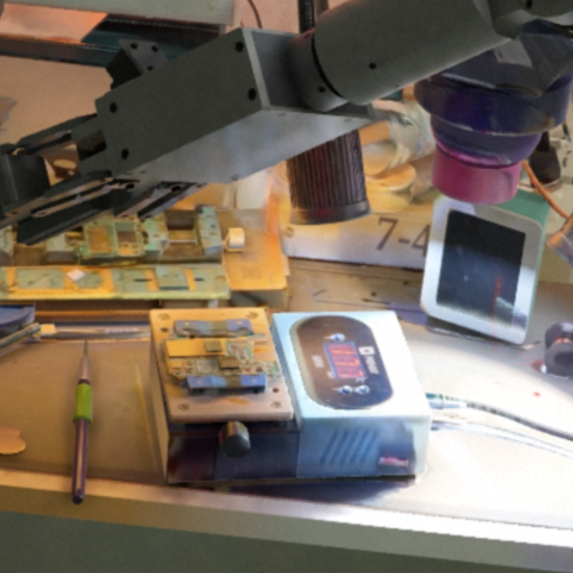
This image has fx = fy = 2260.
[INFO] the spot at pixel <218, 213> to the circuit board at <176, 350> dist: 0.24 metres
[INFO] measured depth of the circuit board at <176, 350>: 1.33 metres
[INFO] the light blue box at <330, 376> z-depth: 1.34 metres
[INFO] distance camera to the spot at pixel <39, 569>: 2.04 metres
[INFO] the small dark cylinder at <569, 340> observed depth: 1.45 metres
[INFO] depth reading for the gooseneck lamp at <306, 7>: 1.30 metres
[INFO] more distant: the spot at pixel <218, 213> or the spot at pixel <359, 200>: The spot at pixel <218, 213>
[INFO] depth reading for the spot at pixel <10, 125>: 1.60 metres
